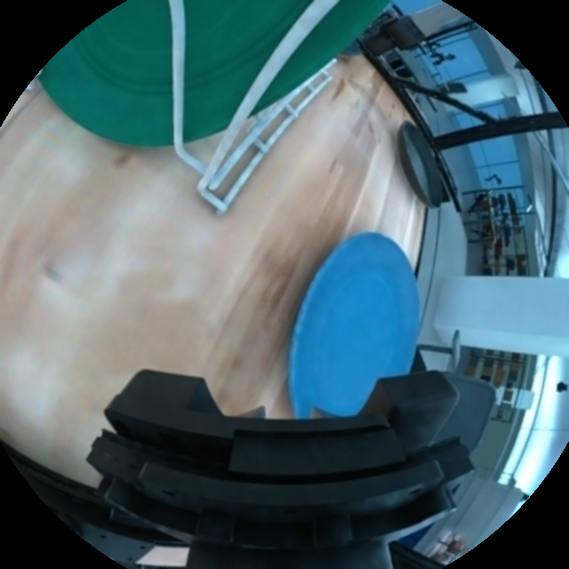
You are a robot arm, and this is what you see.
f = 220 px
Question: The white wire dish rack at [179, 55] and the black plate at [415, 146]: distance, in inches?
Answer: 21 in

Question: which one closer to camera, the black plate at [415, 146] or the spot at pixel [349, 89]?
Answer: the spot at pixel [349, 89]

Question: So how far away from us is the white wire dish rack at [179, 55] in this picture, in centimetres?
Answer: 4 cm

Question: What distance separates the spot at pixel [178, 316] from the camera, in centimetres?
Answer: 15 cm

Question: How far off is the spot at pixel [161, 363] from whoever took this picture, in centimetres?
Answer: 14 cm

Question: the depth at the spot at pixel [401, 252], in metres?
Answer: 0.28 m

